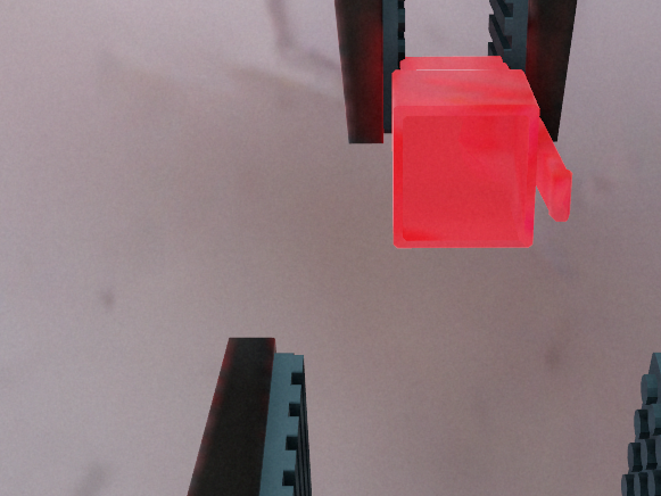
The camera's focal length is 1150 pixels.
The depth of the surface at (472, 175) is 15.0 cm.
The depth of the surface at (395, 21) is 15.2 cm.
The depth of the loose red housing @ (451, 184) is 15.1 cm.
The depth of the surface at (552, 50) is 15.2 cm.
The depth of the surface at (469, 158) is 14.9 cm.
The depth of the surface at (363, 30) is 15.2 cm.
